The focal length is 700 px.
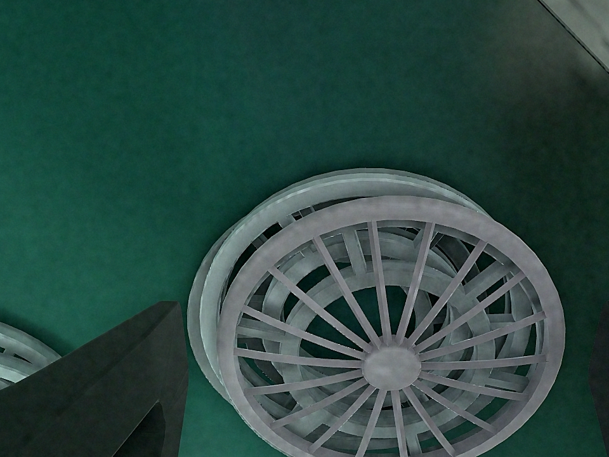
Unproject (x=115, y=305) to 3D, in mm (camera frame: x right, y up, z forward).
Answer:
(-34, -14, 126)

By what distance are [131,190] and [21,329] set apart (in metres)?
0.037

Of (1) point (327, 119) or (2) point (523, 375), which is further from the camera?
(2) point (523, 375)

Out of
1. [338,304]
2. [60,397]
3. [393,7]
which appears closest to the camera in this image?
[60,397]

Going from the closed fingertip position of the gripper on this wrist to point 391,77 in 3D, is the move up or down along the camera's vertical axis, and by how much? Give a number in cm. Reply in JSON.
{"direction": "up", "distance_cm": 3.8}

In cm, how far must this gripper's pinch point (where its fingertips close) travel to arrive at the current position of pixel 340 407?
2.2

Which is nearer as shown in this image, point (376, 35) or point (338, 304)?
point (376, 35)

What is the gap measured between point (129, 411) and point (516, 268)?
0.056 metres

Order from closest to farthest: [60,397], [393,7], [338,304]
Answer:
[60,397] → [393,7] → [338,304]

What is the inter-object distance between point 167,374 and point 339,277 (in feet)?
0.086

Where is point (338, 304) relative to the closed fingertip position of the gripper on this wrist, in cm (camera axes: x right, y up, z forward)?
(-0.6, 0.2, 2.4)

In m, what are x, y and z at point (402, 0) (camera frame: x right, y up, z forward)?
(0.014, 0.032, 0.100)

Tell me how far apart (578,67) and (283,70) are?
4.4 centimetres

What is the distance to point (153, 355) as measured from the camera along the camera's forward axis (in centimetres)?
8.4

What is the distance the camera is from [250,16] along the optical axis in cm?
10.2

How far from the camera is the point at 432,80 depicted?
4.14 inches

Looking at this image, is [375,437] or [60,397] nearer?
[60,397]

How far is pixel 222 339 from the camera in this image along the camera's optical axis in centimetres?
10.3

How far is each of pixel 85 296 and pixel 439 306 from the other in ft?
0.210

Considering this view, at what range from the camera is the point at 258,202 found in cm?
11.6

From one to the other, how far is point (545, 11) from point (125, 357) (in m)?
0.074

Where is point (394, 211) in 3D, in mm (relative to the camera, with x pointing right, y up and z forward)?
(12, 2, 92)

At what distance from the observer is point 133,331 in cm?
8.2

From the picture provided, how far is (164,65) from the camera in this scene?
0.346 feet

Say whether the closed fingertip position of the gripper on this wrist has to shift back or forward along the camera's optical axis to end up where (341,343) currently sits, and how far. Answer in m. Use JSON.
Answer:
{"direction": "forward", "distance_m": 0.028}

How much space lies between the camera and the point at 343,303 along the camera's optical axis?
4.92 inches

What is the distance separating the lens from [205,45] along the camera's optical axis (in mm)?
104
